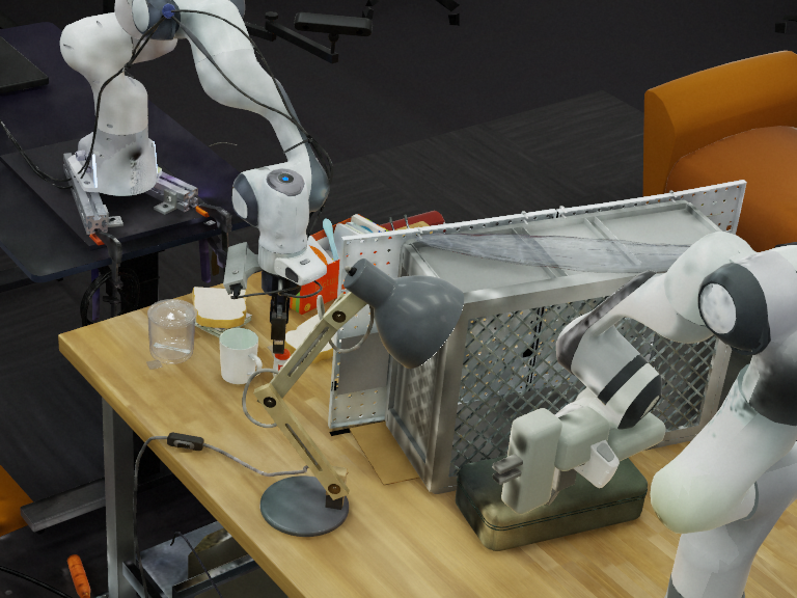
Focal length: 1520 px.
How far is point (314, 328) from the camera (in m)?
2.374
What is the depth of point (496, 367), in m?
2.850
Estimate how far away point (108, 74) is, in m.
3.098
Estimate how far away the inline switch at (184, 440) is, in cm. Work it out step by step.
Actual span ≈ 6.5 cm
Opposite edges: (167, 438), (203, 444)
Span in the image = √((203 − 167)² + (444 − 438)²) = 36 px
Depth = focal length × actual span ÷ span in the image = 1520 × 6.5 ÷ 36 = 274.4 cm
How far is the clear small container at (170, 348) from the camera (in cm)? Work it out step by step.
Actual span ≈ 8.4 cm
Opposite edges: (149, 340), (194, 341)
Span in the image = √((194 − 149)² + (341 − 340)²) = 45 px
Depth = focal length × actual span ÷ span in the image = 1520 × 8.4 ÷ 45 = 283.7 cm
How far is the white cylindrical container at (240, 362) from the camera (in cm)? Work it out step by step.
Actual span ≈ 10.6 cm
Opposite edges: (239, 328), (242, 384)
Span in the image = √((242 − 239)² + (384 − 328)²) = 56 px
Depth = focal length × actual span ÷ span in the image = 1520 × 10.6 ÷ 56 = 287.7 cm
